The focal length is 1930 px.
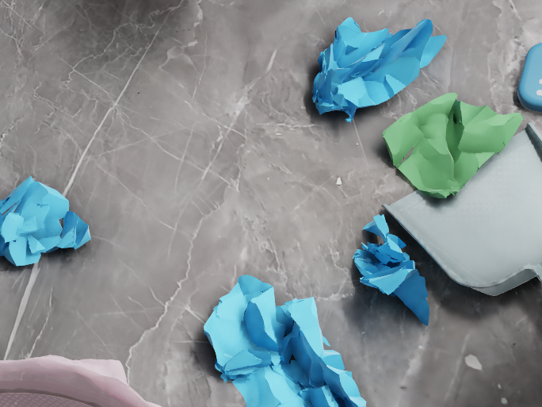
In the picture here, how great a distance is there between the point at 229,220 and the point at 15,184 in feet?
0.56

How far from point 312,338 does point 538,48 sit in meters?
0.30

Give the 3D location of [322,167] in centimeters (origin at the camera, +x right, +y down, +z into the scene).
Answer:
(3.9, -2.7, 145.7)

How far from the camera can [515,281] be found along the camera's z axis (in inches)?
54.28

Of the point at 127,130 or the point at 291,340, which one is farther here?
the point at 127,130

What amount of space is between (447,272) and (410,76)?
0.548 ft

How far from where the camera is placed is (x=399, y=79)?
4.787 ft

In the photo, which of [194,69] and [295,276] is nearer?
[295,276]

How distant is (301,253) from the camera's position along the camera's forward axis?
55.98 inches

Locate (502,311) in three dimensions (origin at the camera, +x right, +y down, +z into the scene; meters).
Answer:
(0.166, 0.077, 1.384)

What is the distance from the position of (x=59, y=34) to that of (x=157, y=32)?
0.258 ft

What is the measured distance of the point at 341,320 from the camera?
1.39 metres

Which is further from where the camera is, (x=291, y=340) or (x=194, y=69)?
(x=194, y=69)

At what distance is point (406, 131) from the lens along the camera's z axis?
4.759 feet

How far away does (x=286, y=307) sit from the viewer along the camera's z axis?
139.4 centimetres

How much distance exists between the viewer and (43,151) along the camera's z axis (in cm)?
148.6

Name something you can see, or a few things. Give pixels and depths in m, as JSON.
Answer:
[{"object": "blue paper scrap", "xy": [367, 73], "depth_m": 1.471}, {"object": "green paper scrap", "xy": [466, 138], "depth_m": 1.436}, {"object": "grey dustpan", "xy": [506, 247], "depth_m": 1.407}]

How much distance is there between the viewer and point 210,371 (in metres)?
1.38
